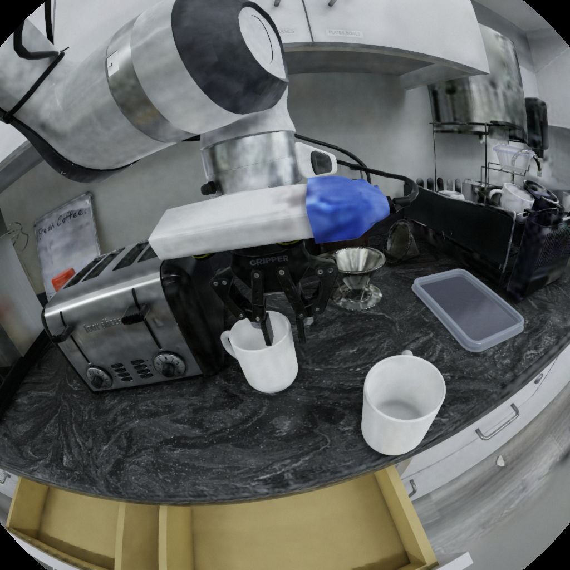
Along the optical axis, the spot at 468,139 is offset behind the spot at 248,80 by 22.1 inches.
Along the camera's viewing axis, the white mug near 410,384 is 9.7 inches out.
Compared with the black dish rack near 482,242, the spot at 384,251 is farther from the lens by 7.5 inches.
The picture puts the black container near 549,229 at a depth of 10.4 inches.
